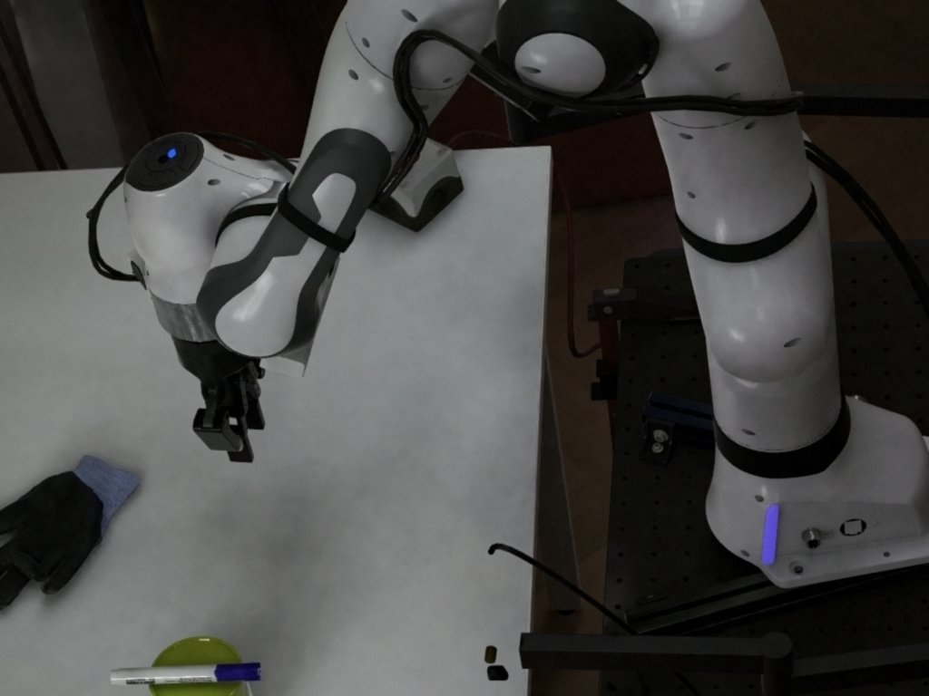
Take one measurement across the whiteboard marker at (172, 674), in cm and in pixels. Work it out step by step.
True size ≈ 9.2 cm
Endpoints: (109, 676), (214, 673)
Apparent size = sqrt((214 - 109)^2 + (676 - 673)^2) = 105 px
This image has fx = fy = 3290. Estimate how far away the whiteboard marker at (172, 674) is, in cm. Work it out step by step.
Distance from the camera = focal length * true size / apparent size = 3290 * 9.2 / 105 = 288.3 cm
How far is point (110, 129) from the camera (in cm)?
417.5
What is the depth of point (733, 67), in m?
2.497
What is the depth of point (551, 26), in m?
2.412
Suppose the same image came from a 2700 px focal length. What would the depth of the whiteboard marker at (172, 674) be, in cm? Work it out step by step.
Distance from the camera = focal length * true size / apparent size = 2700 * 9.2 / 105 = 236.6 cm
